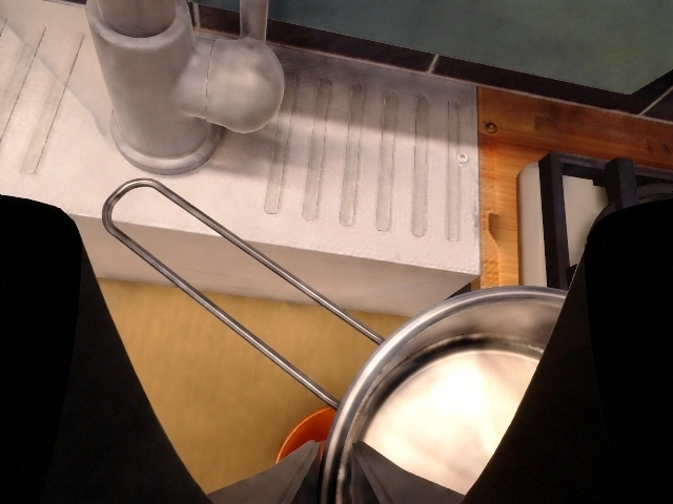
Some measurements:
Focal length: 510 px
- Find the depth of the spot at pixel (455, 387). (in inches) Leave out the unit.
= 5.4
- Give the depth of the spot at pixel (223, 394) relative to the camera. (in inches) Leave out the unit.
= 11.8
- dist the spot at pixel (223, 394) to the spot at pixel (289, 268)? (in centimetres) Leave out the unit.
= 9.2
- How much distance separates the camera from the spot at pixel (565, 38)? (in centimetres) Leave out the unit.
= 21.3
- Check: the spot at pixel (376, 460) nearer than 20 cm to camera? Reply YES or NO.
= YES
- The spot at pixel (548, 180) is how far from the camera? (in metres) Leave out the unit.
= 0.256
